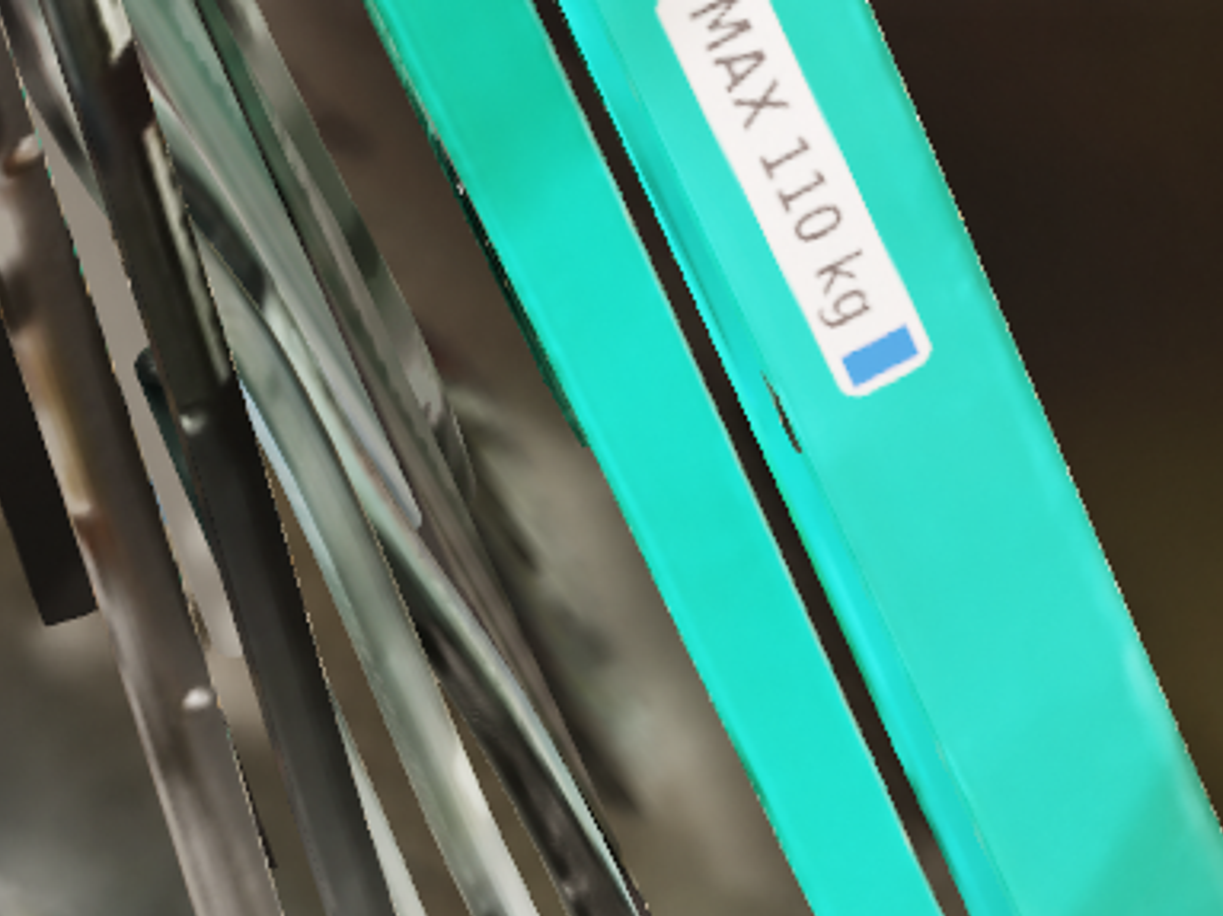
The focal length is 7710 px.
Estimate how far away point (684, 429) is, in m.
2.499
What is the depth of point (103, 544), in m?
2.428
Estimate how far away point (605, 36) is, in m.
2.384
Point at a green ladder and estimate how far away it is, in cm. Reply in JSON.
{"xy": [723, 103], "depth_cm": 240.0}
